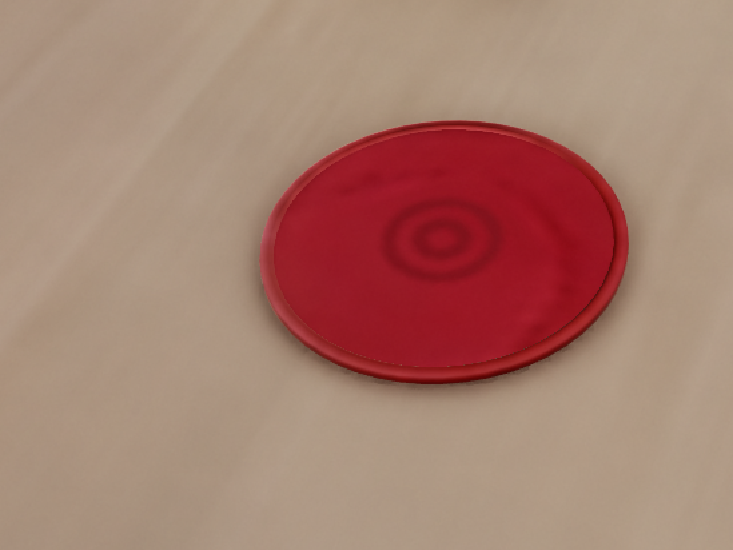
How much distance lies between the red round coaster seen at (485, 224) and the spot at pixel (504, 198), point to point?
=> 0.011 m
Kindly provide the distance between the spot at pixel (433, 203) and the spot at pixel (351, 435).
=> 0.073 m
I need the actual distance from the spot at pixel (660, 362) to the spot at pixel (624, 386), not the on-screen one.
=> 0.011 m
Distance, the spot at pixel (653, 271) to the spot at pixel (688, 526)?
=> 0.073 m
Is the red round coaster seen at (485, 224) out past 0.51 m from the camera?
=> No
What's the distance to the spot at pixel (351, 435) from the camera position?
=> 0.327 m
